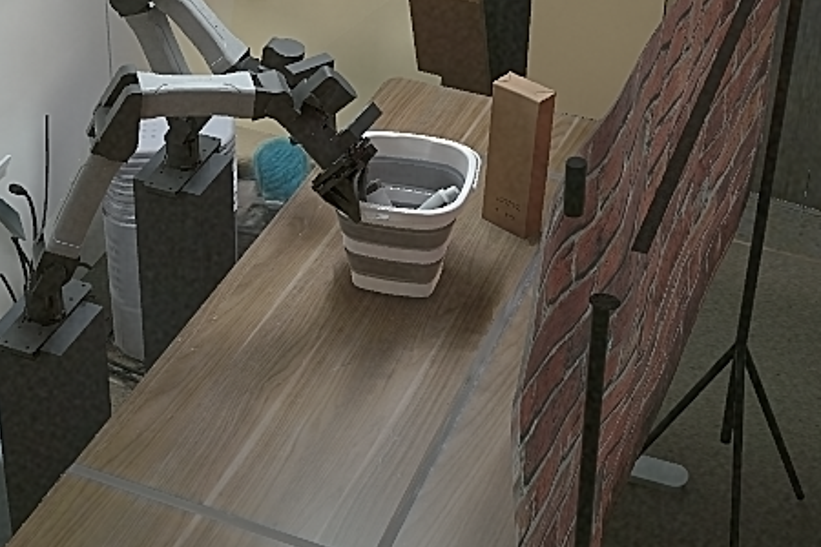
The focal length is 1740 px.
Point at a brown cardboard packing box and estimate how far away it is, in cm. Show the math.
Pixel: (517, 132)
Edges: (487, 152), (548, 159)
Span in the image = √((548 − 487)² + (159 − 152)²) = 61 px
Real span ≈ 10.9 cm
Distance = focal length × real span / span in the image = 1740 × 10.9 / 61 = 310.9 cm
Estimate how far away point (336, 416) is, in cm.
265.8
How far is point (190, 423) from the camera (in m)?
2.652
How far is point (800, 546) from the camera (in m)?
3.572
